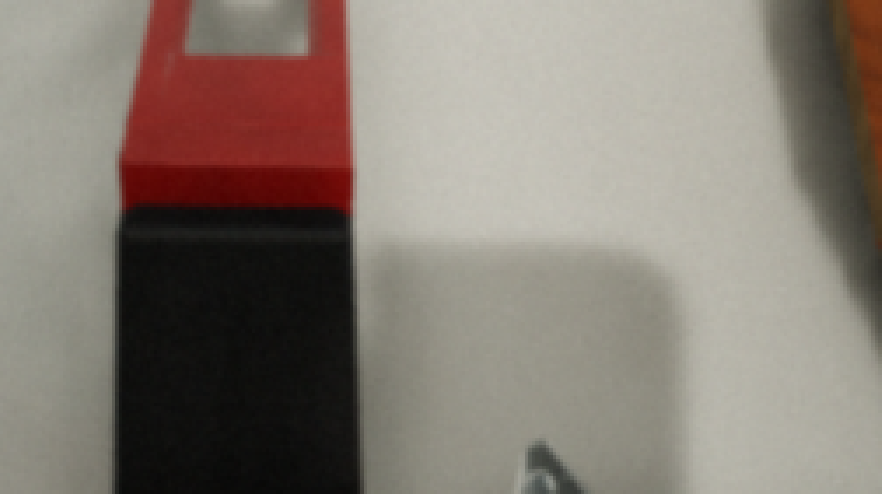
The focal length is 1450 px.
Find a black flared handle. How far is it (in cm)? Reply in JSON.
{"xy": [218, 310], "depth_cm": 10.1}
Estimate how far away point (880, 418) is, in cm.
14.4
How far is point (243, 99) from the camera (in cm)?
10.5
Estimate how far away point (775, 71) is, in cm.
13.9
